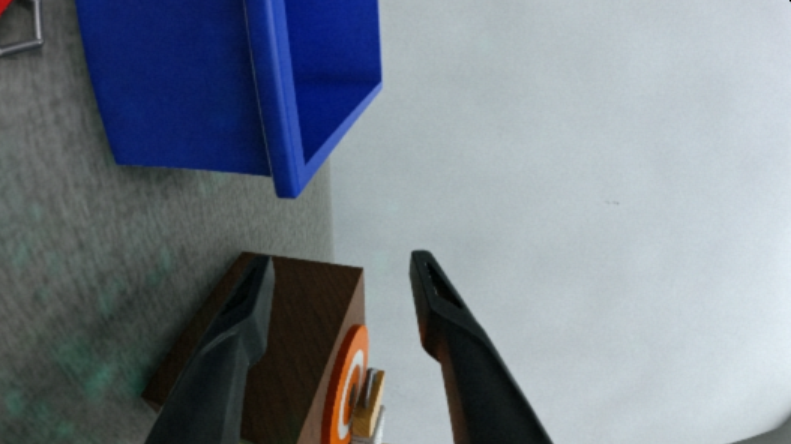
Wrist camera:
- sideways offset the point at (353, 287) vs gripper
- right: 2 mm
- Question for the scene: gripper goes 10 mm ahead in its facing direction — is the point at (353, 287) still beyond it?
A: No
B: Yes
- B
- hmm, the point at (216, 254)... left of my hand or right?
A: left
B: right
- A
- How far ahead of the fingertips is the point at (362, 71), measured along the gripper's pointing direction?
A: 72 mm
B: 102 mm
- B
